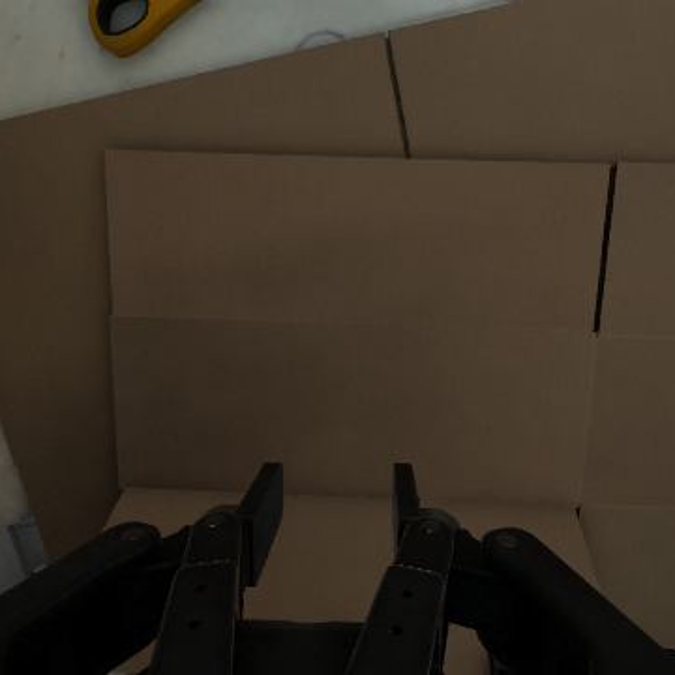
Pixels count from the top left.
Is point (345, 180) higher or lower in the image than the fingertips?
Higher.
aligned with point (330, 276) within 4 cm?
No.
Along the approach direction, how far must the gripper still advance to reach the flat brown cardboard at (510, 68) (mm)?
165 mm.
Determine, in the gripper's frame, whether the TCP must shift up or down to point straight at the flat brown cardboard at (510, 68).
Up.
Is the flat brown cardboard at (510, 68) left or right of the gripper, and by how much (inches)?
Right: 4.0 in.
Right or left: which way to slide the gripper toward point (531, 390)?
Right.
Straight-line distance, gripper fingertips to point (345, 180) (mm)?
207 mm.
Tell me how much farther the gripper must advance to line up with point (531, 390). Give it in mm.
153 mm.
